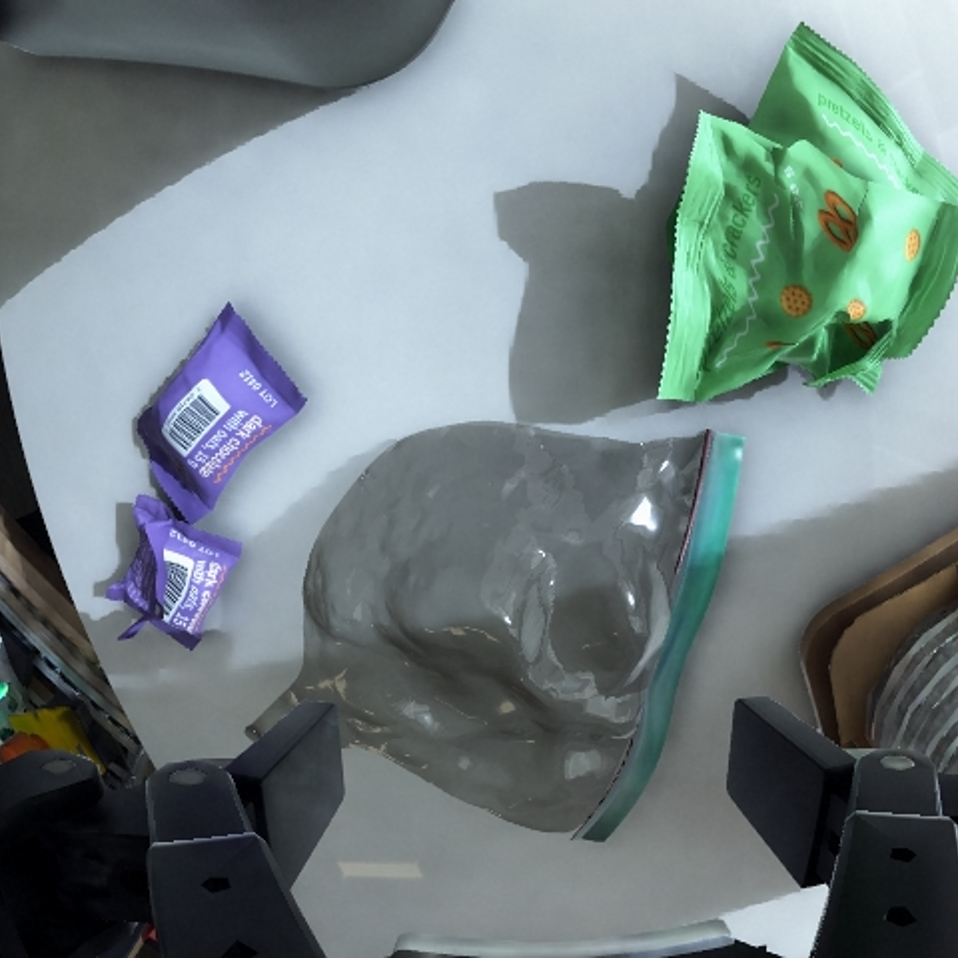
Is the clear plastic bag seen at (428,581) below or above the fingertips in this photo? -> The clear plastic bag seen at (428,581) appears above the fingertips in the photo.
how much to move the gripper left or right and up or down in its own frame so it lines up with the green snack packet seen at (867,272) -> You'd move 9.7 cm right and 11.4 cm up.
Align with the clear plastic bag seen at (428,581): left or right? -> Left, no doubt.
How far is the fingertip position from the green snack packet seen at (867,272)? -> I estimate 15.2 cm.
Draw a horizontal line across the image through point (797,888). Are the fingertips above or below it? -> The fingertips appear above point (797,888) in the image.
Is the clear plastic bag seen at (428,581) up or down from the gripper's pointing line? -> It's up in the gripper's frame.
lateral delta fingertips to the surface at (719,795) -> Best guess: 9.5 cm right.
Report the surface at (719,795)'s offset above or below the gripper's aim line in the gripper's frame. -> Move the gripper 9.2 cm down.
